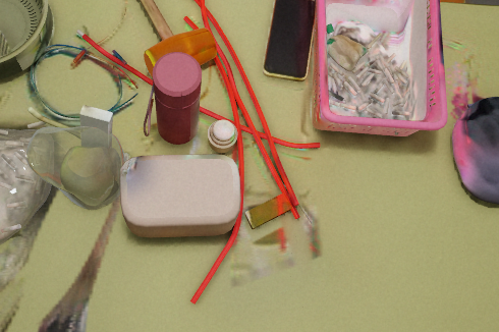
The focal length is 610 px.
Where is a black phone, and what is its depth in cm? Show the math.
Location: (289, 56)
Edges: (268, 34), (311, 42)
Apparent span = √((311 − 268)² + (42 − 34)²) = 44 px
True span ≈ 7.9 cm
Depth = focal length × true span ÷ apparent span = 610 × 7.9 ÷ 44 = 109.5 cm
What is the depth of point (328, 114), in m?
0.962
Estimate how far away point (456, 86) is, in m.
1.110
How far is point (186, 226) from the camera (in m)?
0.913
